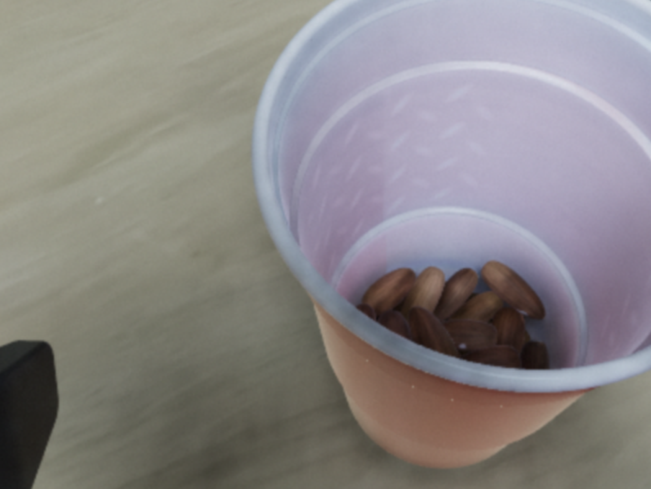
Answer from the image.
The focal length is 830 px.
pixel (453, 327) depth estimate	23.7 cm.
further back: pixel (638, 113) or the almond seen at (529, 305)	The almond seen at (529, 305).
true distance pixel (223, 357) to the almond seen at (529, 305)	9.7 cm.
pixel (383, 40)-to-pixel (390, 319) depth gap	5.7 cm.
